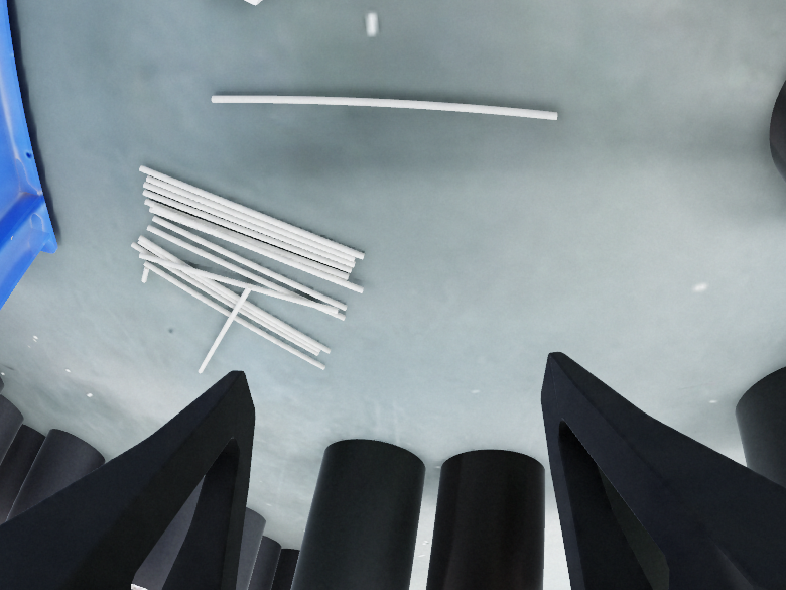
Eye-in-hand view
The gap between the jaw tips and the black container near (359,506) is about 34 centimetres.
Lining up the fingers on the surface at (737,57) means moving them 15 centimetres to the right and 6 centimetres up.
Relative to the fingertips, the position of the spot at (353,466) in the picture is lower.
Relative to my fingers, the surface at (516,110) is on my right.
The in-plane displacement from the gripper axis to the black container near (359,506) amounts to 3 centimetres to the left and 29 centimetres down.
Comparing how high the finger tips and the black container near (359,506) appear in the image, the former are higher.
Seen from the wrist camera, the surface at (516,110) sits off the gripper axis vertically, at 2 centimetres up.
